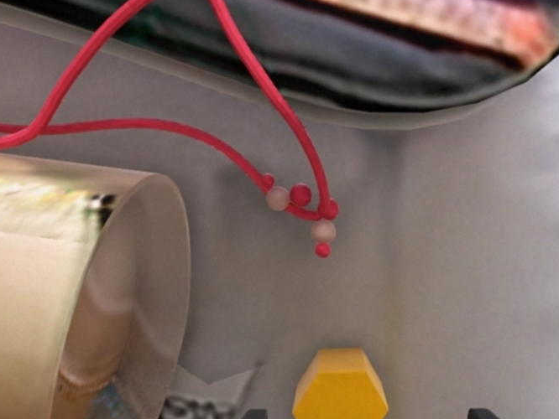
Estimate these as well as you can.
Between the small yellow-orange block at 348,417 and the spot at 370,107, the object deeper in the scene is the small yellow-orange block at 348,417.
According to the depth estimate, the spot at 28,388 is 7 centimeters from the camera.
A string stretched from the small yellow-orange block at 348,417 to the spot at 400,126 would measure 7 centimeters.
